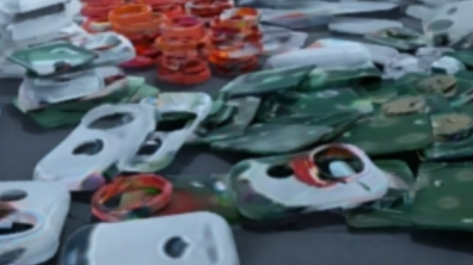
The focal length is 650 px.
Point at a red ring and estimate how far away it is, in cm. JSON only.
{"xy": [103, 211], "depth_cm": 21.6}
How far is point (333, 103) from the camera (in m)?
0.29
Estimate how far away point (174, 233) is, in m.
0.20
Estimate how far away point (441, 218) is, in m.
0.21
